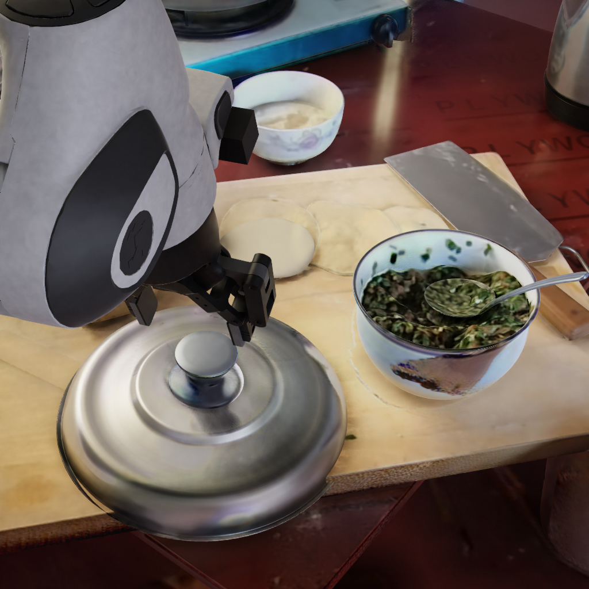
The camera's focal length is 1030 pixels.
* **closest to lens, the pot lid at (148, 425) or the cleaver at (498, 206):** The pot lid.
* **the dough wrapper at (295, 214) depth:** 105.2 centimeters.
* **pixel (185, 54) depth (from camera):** 124.7 centimeters.
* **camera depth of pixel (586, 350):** 91.9 centimeters.
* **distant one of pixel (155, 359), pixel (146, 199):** Pixel (155, 359).
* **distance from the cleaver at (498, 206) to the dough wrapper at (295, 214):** 20.9 centimeters.
